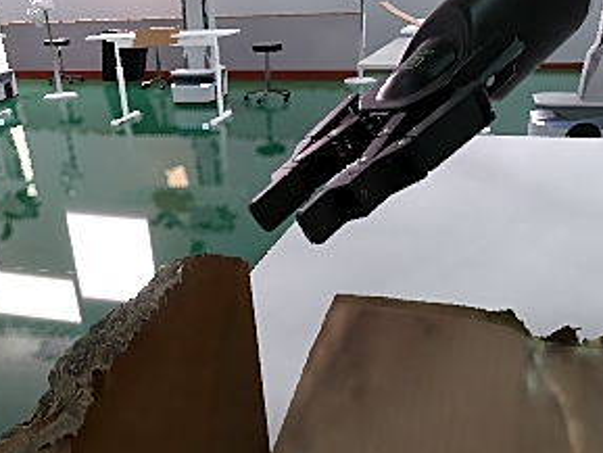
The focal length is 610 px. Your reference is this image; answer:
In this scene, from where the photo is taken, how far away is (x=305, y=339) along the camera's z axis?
0.579 m

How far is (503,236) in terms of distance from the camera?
32.48 inches

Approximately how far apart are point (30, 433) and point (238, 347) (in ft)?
0.464

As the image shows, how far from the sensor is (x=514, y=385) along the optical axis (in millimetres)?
367

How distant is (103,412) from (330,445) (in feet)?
0.597

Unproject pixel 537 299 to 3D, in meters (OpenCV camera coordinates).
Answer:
(0.248, 0.082, 0.652)

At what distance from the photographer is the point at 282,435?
34.7 cm

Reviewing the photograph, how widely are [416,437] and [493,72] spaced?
215 mm

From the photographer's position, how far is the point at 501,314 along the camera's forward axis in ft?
1.351

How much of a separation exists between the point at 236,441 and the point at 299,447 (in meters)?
0.063

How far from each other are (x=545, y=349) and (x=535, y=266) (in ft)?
1.206

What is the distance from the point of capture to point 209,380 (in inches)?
10.43

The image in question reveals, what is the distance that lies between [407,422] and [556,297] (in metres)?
0.370

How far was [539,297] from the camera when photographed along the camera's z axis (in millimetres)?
657

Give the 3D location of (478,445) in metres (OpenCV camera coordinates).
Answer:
(0.100, 0.126, 0.336)

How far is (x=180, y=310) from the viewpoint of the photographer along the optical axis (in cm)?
24.6

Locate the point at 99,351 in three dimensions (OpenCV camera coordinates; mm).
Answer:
(-65, 41, 187)

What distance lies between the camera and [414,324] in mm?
414
